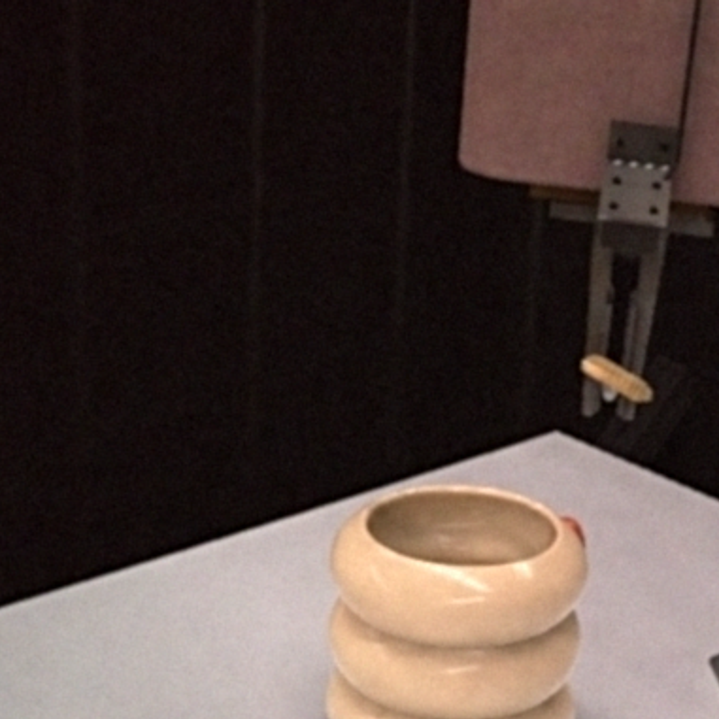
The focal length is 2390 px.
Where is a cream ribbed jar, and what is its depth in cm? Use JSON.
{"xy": [423, 685], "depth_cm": 94.6}
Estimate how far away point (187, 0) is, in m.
2.156
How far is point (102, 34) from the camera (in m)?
2.115
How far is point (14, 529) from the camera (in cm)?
217.3
